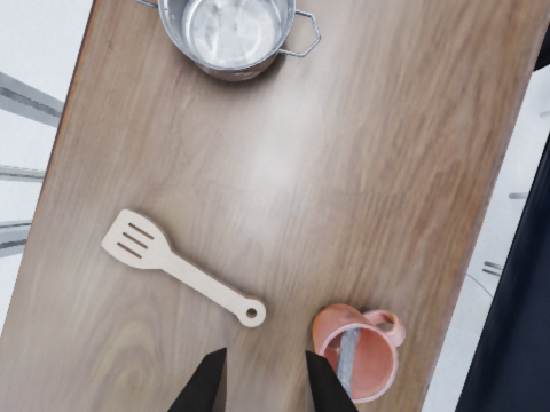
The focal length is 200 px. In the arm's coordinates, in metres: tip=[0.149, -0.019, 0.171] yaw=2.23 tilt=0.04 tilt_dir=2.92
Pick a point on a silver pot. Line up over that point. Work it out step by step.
Silver pot: at (203, 6)
Where the gripper would land: (264, 282)
Error right in the picture ≈ -0.053 m
Error up in the picture ≈ 0.242 m
Picture right, in the arm's axes = (cos(yaw), sin(yaw)) = (cos(2.23), sin(2.23)) = (-0.612, 0.790)
Picture up, in the arm's axes = (-sin(yaw), cos(yaw)) = (-0.790, -0.612)
Move = error right × picture right + error up × picture up = -0.053 × (-0.612, 0.790) + 0.242 × (-0.790, -0.612) = (-0.159, -0.190) m
Goal = tip + move = (0.149, -0.019) + (-0.159, -0.190) = (-0.010, -0.209) m
Distance to move = √((-0.159)² + (-0.190)²) = 0.248 m
Lined up before moving (within 0.02 m)? 0.248 ≥ 0.02, so no
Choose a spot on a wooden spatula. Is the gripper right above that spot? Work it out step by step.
Wooden spatula: at (141, 247)
Where the gripper would land: (264, 282)
Error right in the picture ≈ -0.104 m
Error up in the picture ≈ 0.035 m
Picture right, in the arm's axes = (cos(yaw), sin(yaw)) = (cos(2.23), sin(2.23)) = (-0.612, 0.790)
Picture up, in the arm's axes = (-sin(yaw), cos(yaw)) = (-0.790, -0.612)
Move = error right × picture right + error up × picture up = -0.104 × (-0.612, 0.790) + 0.035 × (-0.790, -0.612) = (0.036, -0.104) m
Goal = tip + move = (0.149, -0.019) + (0.036, -0.104) = (0.185, -0.123) m
Distance to move = √(0.036² + (-0.104)²) = 0.110 m
Lined up (within 0.02 m)? 0.110 ≥ 0.02, so no
